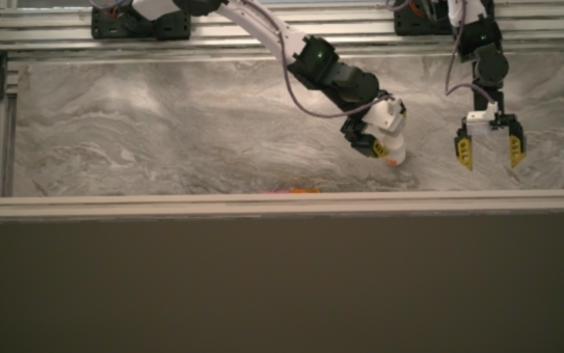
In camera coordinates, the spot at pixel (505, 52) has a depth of 14.8 feet.
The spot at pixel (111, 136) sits 14.7 feet from the camera.
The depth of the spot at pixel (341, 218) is 10.9 feet.
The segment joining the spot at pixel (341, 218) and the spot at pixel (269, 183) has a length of 3.6 feet.
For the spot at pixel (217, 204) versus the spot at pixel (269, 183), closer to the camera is the spot at pixel (217, 204).
